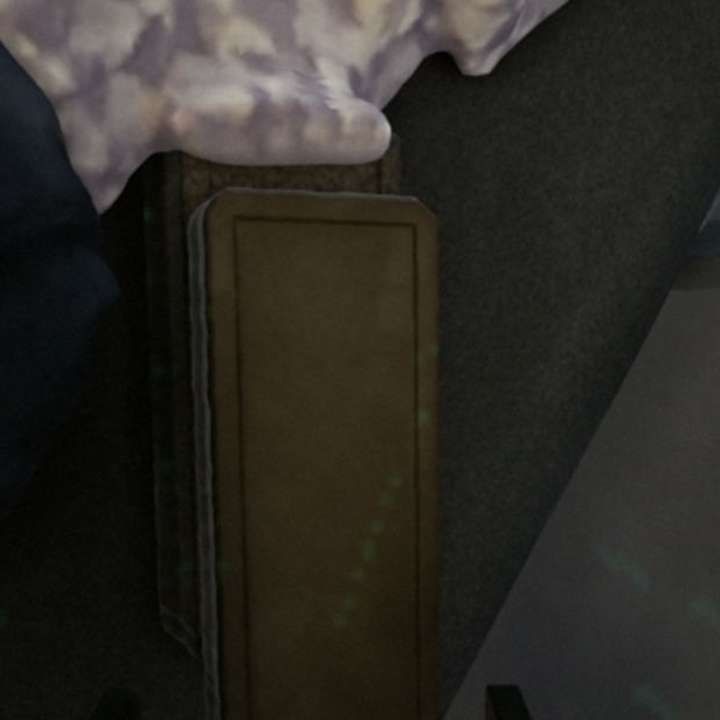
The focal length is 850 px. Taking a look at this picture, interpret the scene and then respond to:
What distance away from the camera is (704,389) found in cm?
52.5

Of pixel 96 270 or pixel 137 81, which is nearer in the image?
pixel 96 270

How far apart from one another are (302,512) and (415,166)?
118mm

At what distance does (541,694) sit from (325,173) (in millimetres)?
538

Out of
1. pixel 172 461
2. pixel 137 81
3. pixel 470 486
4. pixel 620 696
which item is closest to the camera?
pixel 137 81

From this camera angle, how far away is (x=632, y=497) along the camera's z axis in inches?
22.42

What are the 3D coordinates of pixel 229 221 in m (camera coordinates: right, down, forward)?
(-0.026, -0.027, 0.169)

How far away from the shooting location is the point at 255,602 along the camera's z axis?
176mm

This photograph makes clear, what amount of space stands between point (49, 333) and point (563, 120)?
17.4cm

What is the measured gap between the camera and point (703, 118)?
0.917 feet

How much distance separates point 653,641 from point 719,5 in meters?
0.395

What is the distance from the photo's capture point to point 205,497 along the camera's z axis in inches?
7.35

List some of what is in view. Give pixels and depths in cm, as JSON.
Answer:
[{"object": "eraser", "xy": [351, 592], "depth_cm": 18.3}]

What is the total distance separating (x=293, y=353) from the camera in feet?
0.578

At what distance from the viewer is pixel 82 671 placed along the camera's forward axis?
8.93 inches

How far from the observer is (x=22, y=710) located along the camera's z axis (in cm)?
22.3

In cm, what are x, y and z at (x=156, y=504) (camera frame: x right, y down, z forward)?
(-5.5, 3.9, 22.6)

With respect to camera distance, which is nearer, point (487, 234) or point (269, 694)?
point (269, 694)
